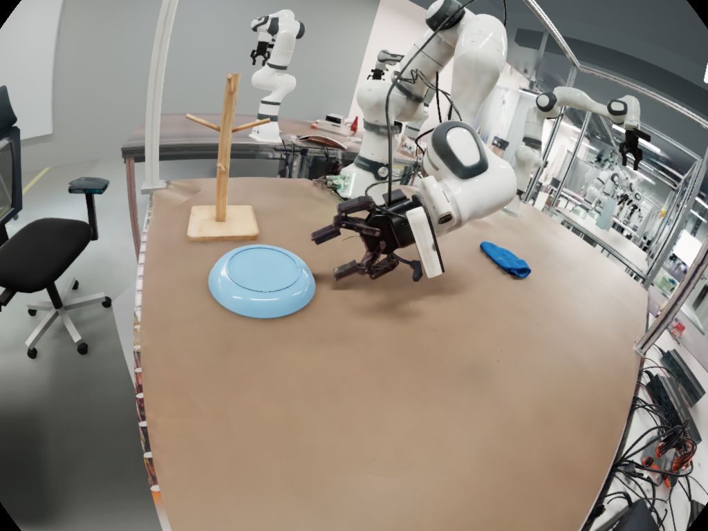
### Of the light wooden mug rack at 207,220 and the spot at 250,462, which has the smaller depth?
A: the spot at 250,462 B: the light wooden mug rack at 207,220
A

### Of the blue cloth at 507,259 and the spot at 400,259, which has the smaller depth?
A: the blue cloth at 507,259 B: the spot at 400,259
B

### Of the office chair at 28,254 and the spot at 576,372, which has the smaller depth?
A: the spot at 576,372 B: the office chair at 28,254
A

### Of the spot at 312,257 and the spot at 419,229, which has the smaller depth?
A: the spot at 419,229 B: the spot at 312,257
A

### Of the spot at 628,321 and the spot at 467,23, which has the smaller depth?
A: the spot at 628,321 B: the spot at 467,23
B

